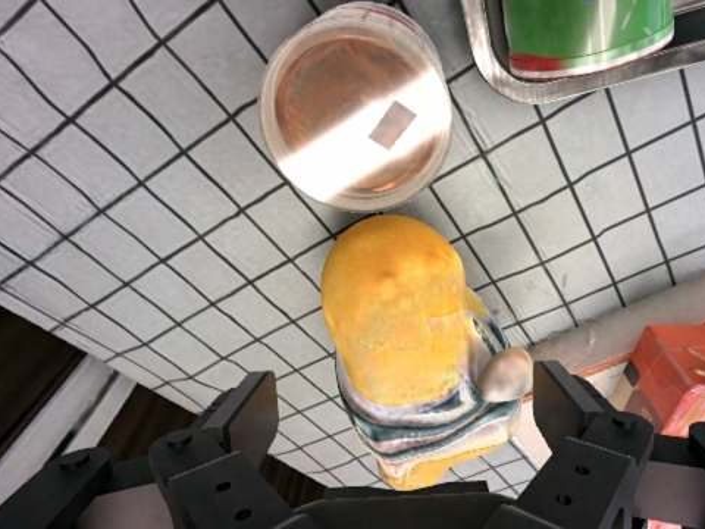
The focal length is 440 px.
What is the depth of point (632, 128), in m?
0.257
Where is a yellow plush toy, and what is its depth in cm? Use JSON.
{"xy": [398, 396], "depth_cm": 23.5}
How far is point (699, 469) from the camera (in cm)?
9.1
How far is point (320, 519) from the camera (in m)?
0.074
